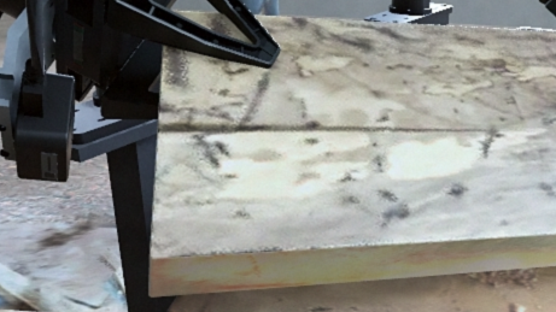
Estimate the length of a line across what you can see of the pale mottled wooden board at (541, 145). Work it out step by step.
Real size: about 14.3 cm
Edge pixels: (533, 30), (551, 266)
Size in pixels = sqrt((551 - 533)^2 + (266 - 30)^2) = 237 px
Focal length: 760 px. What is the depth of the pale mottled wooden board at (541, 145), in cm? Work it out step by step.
Depth = focal length * real size / size in pixels = 760 * 14.3 / 237 = 45.9 cm
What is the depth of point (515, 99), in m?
0.433
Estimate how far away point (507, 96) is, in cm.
43.2
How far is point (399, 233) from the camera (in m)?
0.372
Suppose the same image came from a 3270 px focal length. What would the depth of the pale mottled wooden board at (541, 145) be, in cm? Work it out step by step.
Depth = focal length * real size / size in pixels = 3270 * 14.3 / 237 = 197.3 cm
